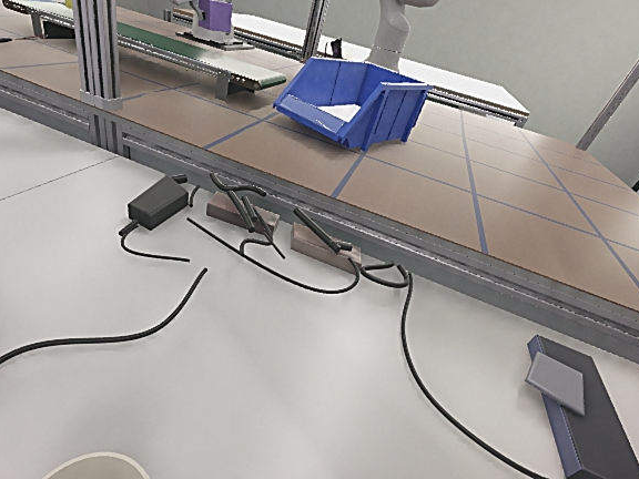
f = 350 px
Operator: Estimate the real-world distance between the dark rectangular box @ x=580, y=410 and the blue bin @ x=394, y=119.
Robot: 64.6 cm
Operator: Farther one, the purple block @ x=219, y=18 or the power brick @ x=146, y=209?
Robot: The purple block
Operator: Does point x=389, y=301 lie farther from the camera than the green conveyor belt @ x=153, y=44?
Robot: No
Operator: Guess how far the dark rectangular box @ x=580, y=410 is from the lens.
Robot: 39.4 cm
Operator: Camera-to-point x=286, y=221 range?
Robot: 64.6 cm
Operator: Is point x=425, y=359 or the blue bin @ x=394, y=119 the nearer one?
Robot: Point x=425, y=359
